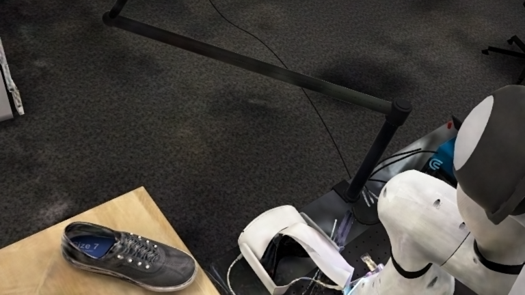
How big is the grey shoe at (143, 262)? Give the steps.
Actual size ≈ 22.9 cm
Edges: (61, 237), (194, 278)
Size in pixels = √((194 − 61)² + (278 − 237)²) = 139 px
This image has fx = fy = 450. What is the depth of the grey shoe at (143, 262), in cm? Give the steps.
Depth = focal length × actual size / size in pixels = 450 × 22.9 / 139 = 74.1 cm
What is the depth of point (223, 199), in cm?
198.6
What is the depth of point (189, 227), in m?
1.86
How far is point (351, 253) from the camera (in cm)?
102.9
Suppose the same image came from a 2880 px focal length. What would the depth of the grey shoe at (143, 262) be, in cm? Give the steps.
Depth = focal length × actual size / size in pixels = 2880 × 22.9 / 139 = 474.5 cm
